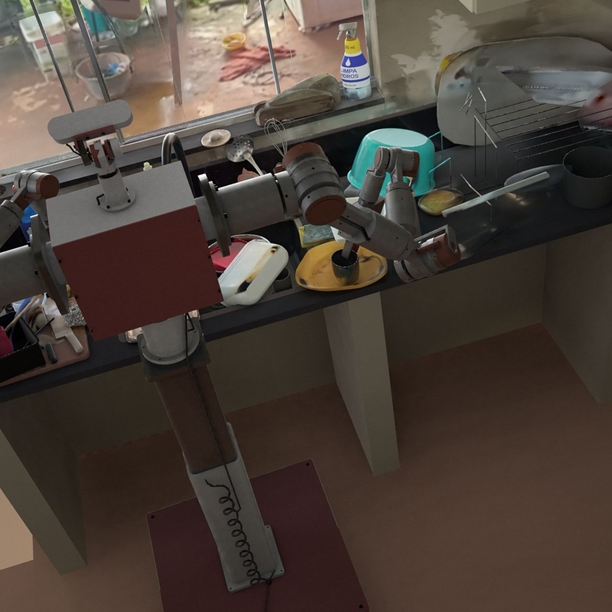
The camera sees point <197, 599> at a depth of 2.56m.
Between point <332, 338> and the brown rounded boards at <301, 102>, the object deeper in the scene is point <332, 338>.
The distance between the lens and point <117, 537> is 3.11m.
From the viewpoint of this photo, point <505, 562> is 2.83m away.
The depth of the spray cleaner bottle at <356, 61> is 2.57m.
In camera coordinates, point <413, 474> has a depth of 3.13m.
